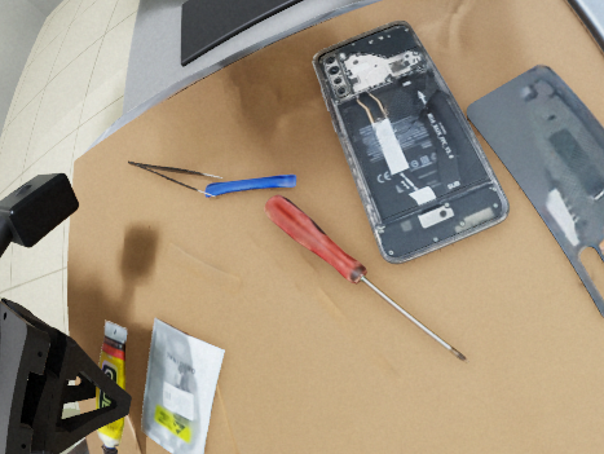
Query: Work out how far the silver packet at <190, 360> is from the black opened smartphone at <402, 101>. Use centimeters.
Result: 21.9 cm.
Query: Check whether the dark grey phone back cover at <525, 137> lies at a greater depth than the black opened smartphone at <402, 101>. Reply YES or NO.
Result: NO.
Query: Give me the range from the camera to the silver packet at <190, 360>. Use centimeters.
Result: 22.2 cm.
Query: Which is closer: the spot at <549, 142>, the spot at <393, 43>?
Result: The spot at <549, 142>.
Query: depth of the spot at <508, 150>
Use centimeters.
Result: 17.0 cm.
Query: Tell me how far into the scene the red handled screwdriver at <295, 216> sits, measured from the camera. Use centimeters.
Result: 20.0 cm.
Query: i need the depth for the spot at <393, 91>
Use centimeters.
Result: 20.1 cm.
